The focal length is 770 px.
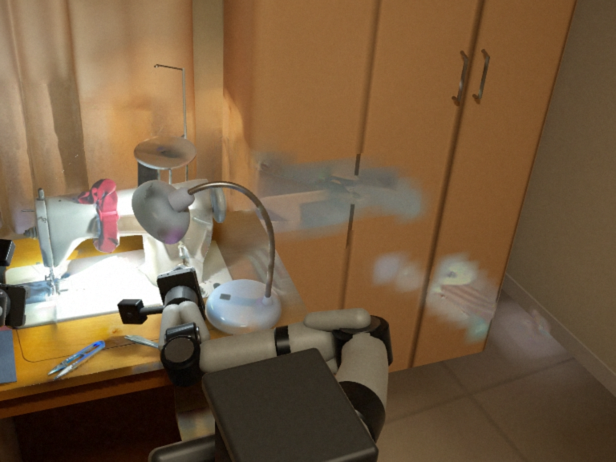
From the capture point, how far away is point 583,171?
2343 mm

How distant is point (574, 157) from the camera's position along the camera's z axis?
2.365 m

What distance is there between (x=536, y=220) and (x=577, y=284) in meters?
0.254

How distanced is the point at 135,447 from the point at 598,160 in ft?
5.077

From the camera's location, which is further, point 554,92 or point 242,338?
point 554,92

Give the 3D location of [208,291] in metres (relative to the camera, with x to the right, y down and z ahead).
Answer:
(-0.192, 0.118, 1.497)

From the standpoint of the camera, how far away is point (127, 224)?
1392 millimetres

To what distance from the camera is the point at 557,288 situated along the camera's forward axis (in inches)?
100.59

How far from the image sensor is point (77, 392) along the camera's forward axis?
4.434 ft

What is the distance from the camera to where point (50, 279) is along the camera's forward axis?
4.723 ft

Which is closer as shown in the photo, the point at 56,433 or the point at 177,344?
the point at 177,344

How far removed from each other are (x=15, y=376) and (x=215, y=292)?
0.380m

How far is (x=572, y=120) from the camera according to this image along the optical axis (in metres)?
2.344

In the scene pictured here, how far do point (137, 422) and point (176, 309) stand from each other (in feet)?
2.635

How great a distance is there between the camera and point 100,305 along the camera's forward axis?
143.7 centimetres

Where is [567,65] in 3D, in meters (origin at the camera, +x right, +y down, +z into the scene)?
(0.780, -0.498, 2.318)

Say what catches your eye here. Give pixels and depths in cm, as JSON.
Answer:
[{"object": "blue thread snips", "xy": [88, 354], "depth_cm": 132.4}, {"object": "round shallow dish", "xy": [161, 156], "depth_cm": 143.4}]

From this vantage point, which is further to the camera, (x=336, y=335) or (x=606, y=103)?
(x=606, y=103)
